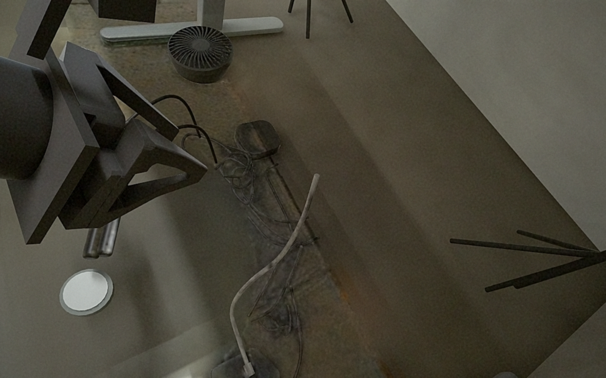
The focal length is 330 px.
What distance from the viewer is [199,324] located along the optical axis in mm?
750

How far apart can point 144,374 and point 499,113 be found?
62.47 inches

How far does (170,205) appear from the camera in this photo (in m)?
0.87

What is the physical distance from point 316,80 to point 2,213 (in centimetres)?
103.0

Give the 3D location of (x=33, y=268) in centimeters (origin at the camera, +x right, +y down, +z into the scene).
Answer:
(-57.3, 16.8, 71.1)

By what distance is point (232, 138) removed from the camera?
104.0 centimetres

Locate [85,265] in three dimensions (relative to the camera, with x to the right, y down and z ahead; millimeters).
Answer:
(-482, 170, 743)

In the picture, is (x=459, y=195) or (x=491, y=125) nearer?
(x=459, y=195)

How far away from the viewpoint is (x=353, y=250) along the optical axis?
96.4cm

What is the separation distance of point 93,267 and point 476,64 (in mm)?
1623

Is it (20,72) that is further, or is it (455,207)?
(455,207)

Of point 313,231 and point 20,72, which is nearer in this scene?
point 20,72

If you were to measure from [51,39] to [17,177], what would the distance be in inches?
2.69

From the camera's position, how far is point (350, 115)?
49.37 inches

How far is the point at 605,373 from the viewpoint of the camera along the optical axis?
0.76 m

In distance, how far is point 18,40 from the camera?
7.12 inches

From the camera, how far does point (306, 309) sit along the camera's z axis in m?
0.84

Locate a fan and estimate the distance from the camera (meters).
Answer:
(189, 45), 1.072 meters
